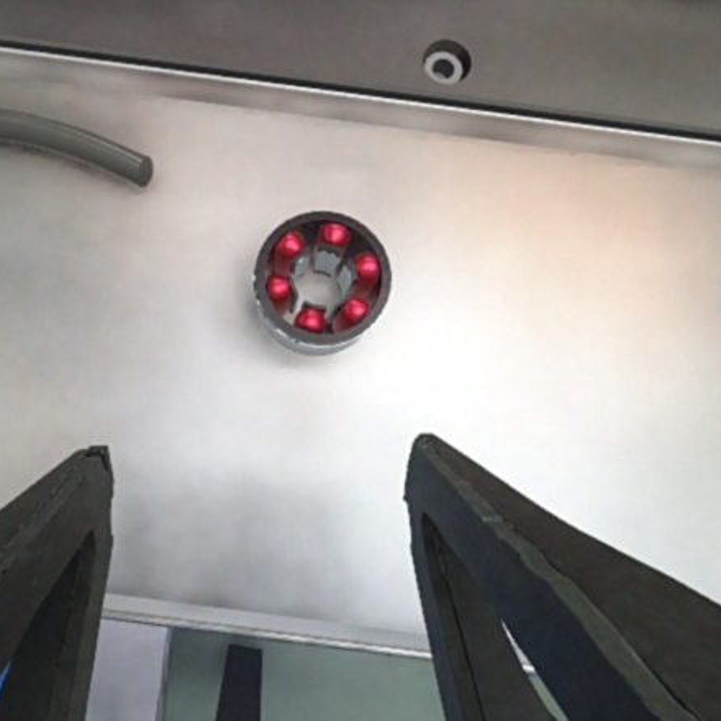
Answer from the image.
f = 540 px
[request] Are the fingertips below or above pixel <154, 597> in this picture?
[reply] Above
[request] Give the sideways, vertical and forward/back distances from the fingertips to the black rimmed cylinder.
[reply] Right by 0.011 m, up by 0.002 m and forward by 0.042 m
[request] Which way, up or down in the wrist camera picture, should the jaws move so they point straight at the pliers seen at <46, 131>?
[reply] Up
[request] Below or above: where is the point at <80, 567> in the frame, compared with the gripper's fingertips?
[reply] Below
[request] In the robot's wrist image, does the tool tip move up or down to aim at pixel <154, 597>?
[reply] Down
